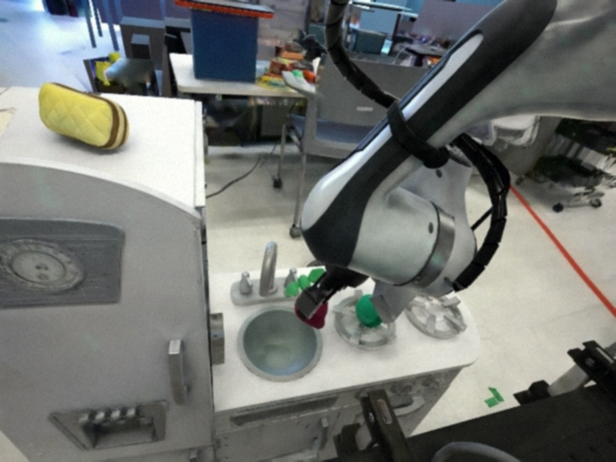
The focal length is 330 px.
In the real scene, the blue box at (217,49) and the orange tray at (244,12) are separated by 0.192 meters, point to point.
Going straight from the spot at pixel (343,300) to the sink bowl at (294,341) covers 0.136 meters.
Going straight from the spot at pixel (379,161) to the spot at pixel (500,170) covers 0.138 meters.
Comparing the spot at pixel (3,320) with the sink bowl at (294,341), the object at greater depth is the sink bowl at (294,341).
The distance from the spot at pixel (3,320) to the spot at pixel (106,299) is 0.095 meters.
